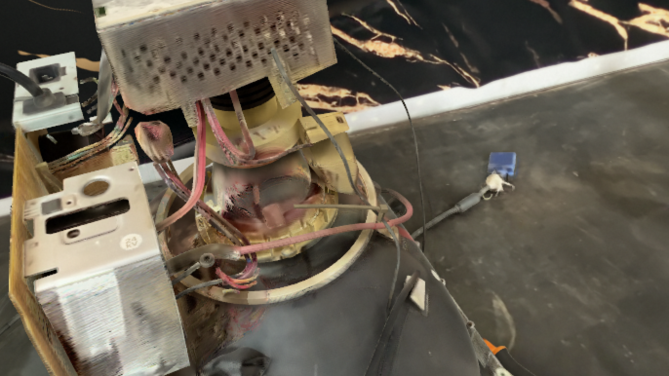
Input: What distance is the pink wire @ (281,243) from the camera at?
A) 29.6 centimeters
B) 60.0 centimeters
Output: A
Input: Where along the depth axis is the thin grey wire @ (285,77), counting from the camera?
A) 4.1 centimeters
B) 24.6 centimeters
C) 7.4 centimeters
D) 13.5 centimeters
Output: B
Input: Taking depth into account, what's the distance between the pink wire @ (281,243) and the thin grey wire @ (285,77)?
A) 21.7 centimeters
B) 10.0 centimeters
Output: B
Input: What's the distance from my viewpoint to the thin beige rod @ (384,208)?
A) 11.9 centimeters
B) 50.5 centimeters
C) 19.2 centimeters
D) 31.2 centimeters
Output: D
Input: Note to self: check how much farther the blue block @ (503,163) is from the camera than pixel (284,260).
A) 49.1 centimeters
B) 31.8 centimeters
Output: B
Input: Please determine how far apart the blue block @ (503,163) and the thin beige rod @ (384,208) are.
A) 177.5 centimeters
B) 83.8 centimeters
C) 39.6 centimeters
Output: C
Input: How far into the scene is pixel (113,267), counting from the camera?
A) 5.9 centimeters
B) 11.3 centimeters
C) 21.8 centimeters
Output: C
